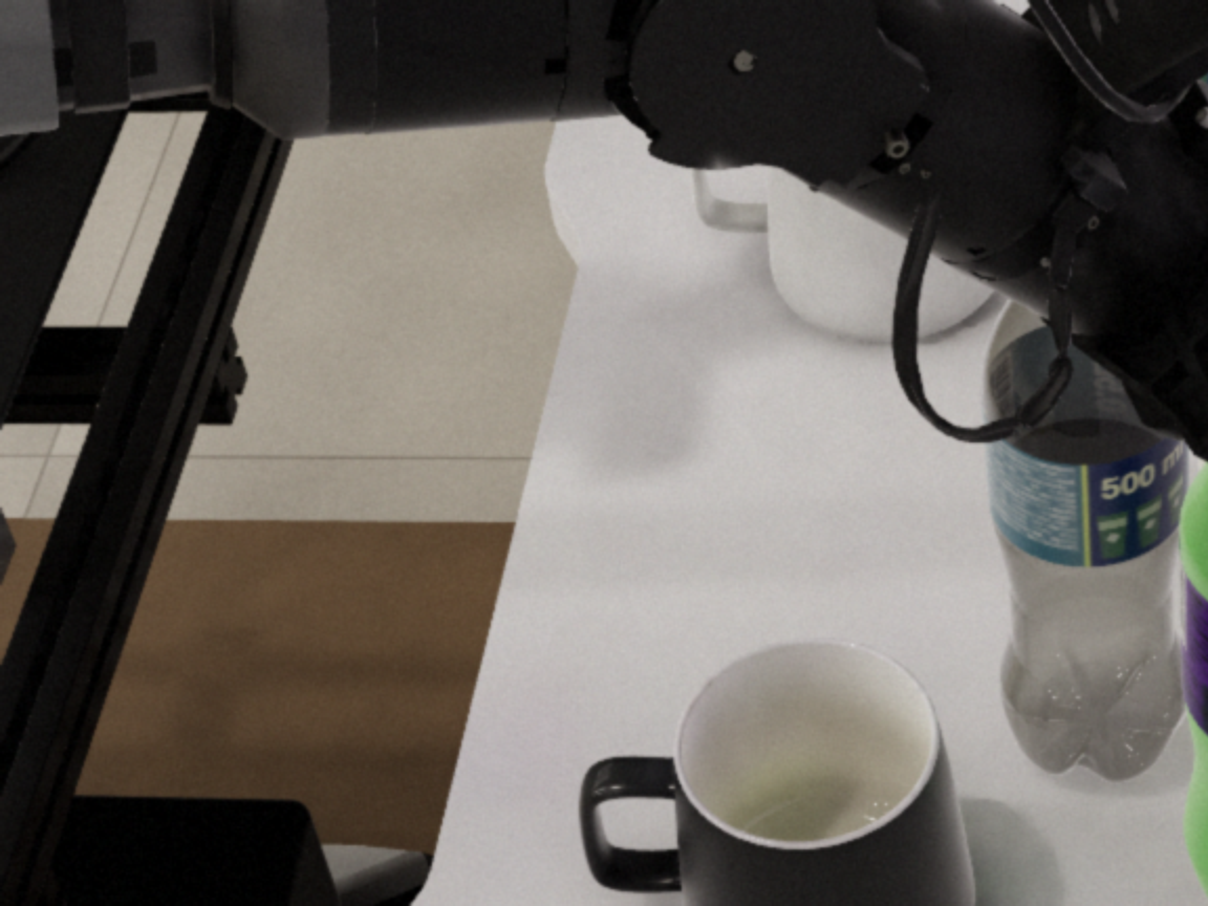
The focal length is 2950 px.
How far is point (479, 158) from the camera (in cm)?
236.1
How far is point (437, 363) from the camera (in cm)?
219.6
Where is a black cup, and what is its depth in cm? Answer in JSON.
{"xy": [779, 800], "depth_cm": 97.8}
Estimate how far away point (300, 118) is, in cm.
59.7
